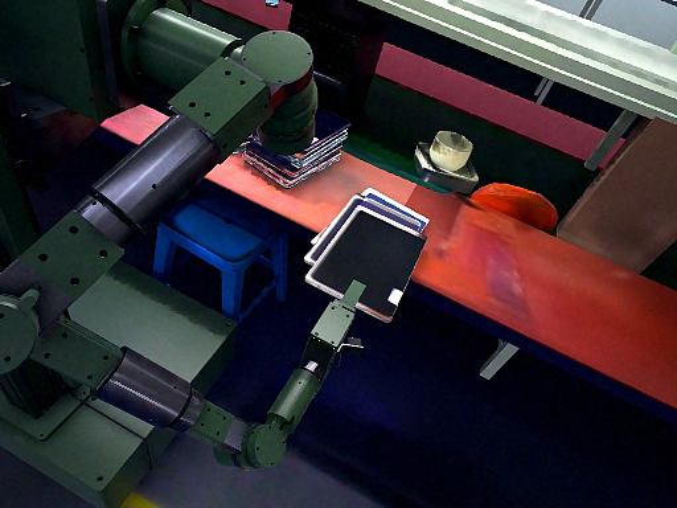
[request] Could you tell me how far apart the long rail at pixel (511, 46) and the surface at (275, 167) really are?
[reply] 0.63 m
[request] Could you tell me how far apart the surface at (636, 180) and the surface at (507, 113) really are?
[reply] 0.86 m
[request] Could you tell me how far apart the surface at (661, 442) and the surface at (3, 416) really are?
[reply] 2.13 m
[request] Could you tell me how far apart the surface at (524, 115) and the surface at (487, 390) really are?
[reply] 1.16 m
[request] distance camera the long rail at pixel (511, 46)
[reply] 1.00 m
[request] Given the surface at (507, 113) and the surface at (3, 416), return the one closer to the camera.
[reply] The surface at (3, 416)
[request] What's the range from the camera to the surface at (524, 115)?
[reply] 1.82 m
